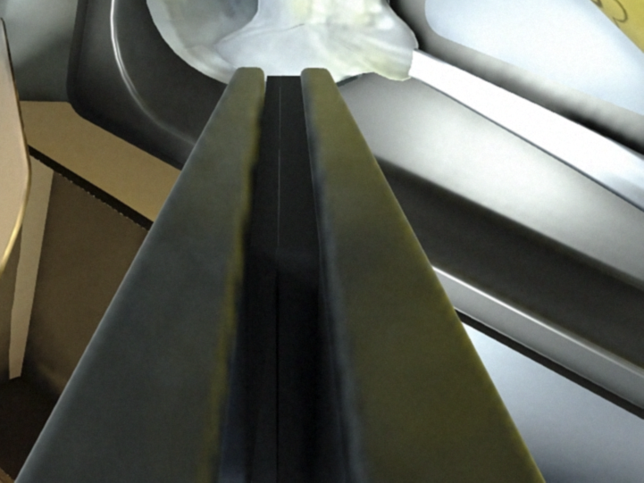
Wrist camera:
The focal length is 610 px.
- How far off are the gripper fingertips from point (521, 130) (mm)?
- 220 mm.
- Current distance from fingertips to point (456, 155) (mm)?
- 237 mm.
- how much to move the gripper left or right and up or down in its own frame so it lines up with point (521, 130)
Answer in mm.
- Right: 111 mm, down: 55 mm.
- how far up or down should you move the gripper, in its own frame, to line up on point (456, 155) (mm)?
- Down: 77 mm.
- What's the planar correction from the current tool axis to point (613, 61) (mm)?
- Right: 148 mm, down: 24 mm.
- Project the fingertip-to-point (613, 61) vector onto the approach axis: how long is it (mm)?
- 184 mm.
